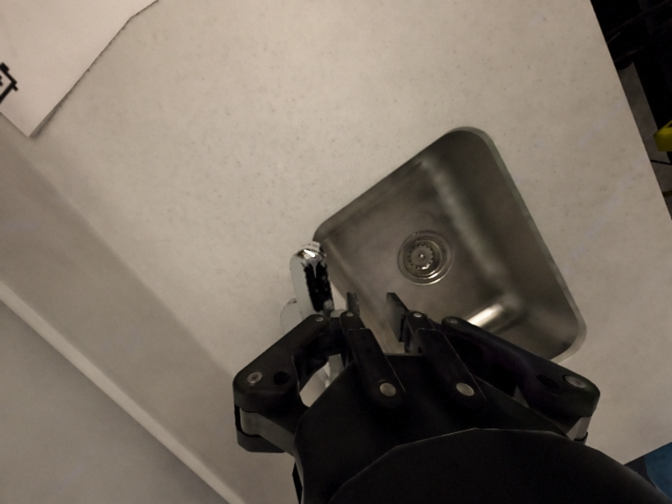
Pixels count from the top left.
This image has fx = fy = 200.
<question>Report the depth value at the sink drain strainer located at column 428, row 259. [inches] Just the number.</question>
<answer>17.9</answer>
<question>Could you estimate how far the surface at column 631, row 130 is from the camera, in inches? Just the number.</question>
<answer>9.7</answer>
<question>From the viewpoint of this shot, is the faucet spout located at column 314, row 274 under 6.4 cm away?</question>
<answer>No</answer>
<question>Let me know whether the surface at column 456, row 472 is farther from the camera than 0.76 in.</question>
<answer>Yes</answer>
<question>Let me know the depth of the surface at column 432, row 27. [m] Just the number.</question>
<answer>0.224</answer>
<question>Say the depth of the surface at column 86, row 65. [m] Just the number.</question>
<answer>0.227</answer>
